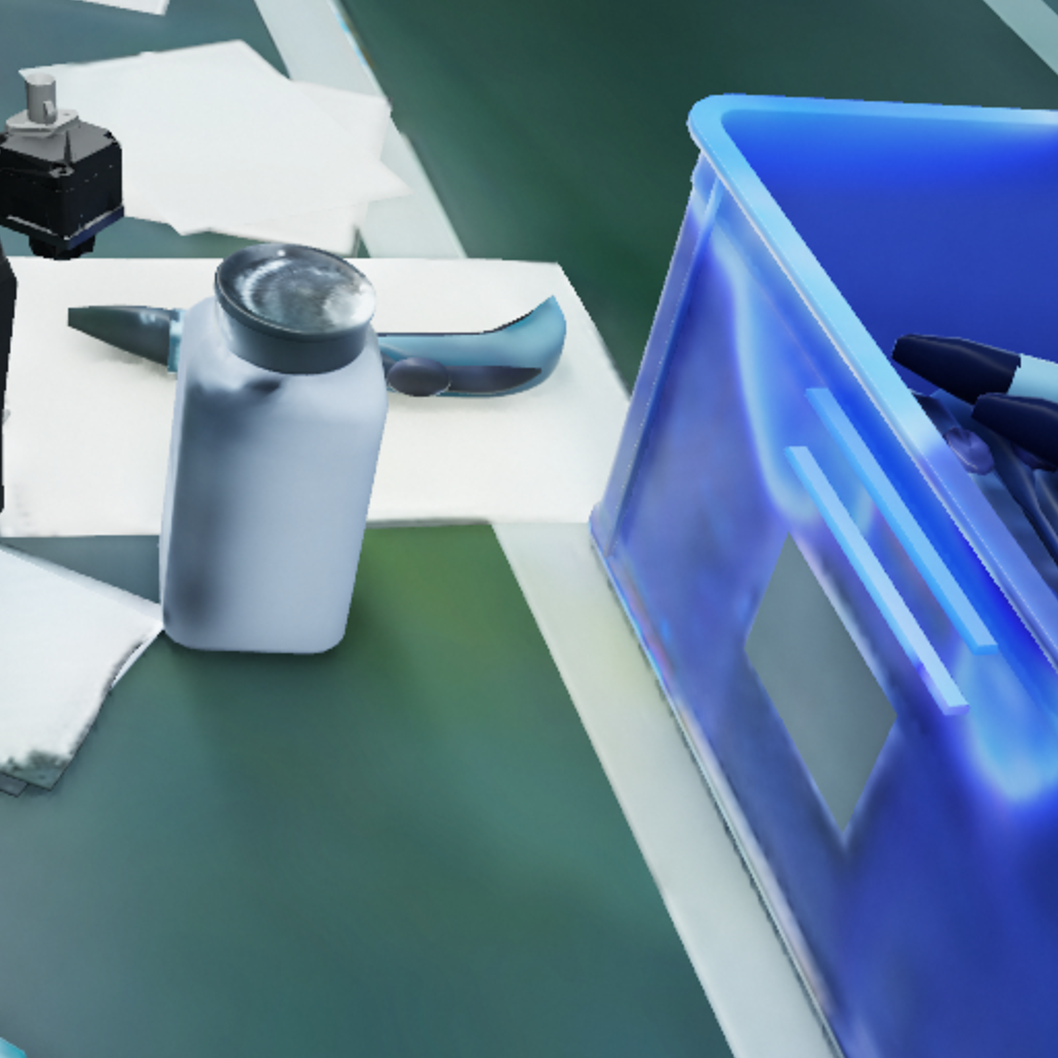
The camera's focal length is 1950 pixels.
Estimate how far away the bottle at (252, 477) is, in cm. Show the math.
True size ≈ 6.6 cm
Endpoints: (167, 468), (371, 491)
Size in the image = √((371 − 167)² + (491 − 468)²) = 205 px
Distance from the camera = focal length × true size ÷ size in the image = 1950 × 6.6 ÷ 205 = 62.8 cm
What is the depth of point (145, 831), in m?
0.579
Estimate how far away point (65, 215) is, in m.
0.500
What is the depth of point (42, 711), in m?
0.599
